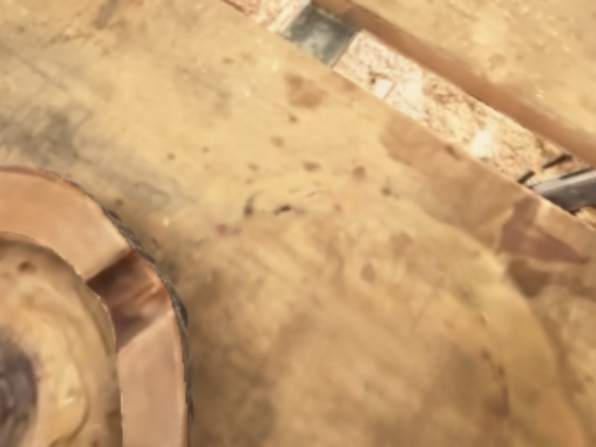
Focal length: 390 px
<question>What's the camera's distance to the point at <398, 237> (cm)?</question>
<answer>19.4 cm</answer>
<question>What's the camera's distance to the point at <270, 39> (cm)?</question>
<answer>19.4 cm</answer>
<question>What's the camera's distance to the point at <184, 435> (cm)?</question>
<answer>11.7 cm</answer>
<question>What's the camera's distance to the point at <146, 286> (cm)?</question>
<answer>12.4 cm</answer>
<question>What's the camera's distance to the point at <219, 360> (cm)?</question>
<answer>17.0 cm</answer>
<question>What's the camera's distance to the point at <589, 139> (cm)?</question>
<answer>22.4 cm</answer>
